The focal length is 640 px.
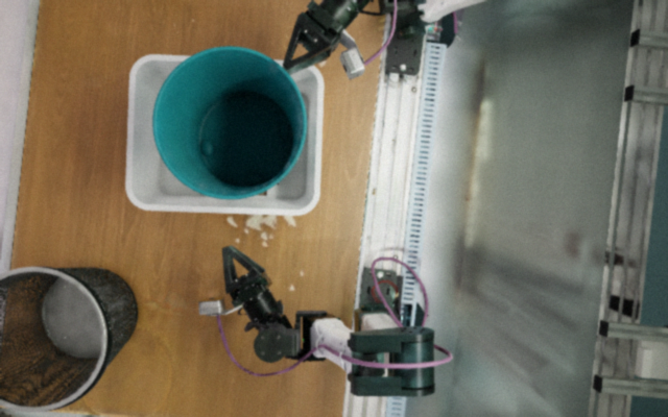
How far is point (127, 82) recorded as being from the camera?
1311 millimetres

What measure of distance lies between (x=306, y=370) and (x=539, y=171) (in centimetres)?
64.2

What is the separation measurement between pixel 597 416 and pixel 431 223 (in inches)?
21.29

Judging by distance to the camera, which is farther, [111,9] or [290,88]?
[111,9]

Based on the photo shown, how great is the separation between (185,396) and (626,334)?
92.1 cm

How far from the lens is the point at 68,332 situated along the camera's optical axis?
4.249 feet

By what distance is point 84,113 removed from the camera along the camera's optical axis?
130.8 cm

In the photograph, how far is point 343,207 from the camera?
1.330m

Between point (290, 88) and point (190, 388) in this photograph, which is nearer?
point (290, 88)

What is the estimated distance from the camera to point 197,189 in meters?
1.027

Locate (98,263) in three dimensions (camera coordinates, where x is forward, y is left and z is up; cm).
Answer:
(131.0, 48.1, -11.2)

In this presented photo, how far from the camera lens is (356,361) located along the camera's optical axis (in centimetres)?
92.9

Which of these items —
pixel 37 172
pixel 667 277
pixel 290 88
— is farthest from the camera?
pixel 667 277

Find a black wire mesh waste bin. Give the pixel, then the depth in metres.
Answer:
(109, 353), 1.051 metres

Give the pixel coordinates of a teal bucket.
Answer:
(208, 143)

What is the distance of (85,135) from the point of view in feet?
4.291

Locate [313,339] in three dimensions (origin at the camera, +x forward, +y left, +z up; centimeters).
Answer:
(110.2, 3.5, -22.5)

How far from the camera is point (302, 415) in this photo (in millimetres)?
1328

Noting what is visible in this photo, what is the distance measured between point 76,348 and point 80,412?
0.134 m
